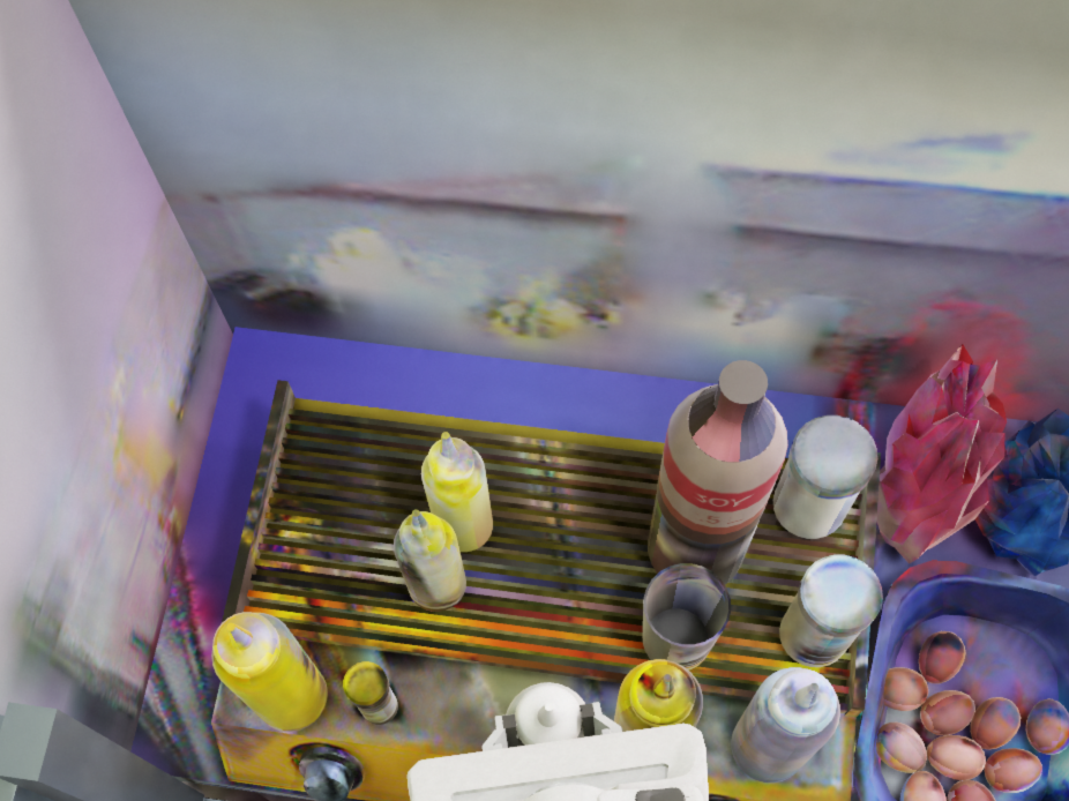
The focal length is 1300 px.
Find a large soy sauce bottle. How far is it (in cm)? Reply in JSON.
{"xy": [712, 496], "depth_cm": 92.9}
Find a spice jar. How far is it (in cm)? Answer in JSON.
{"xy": [820, 481], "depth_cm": 105.0}
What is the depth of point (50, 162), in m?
0.951
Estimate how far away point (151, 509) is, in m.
1.243
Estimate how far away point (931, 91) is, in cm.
90.6
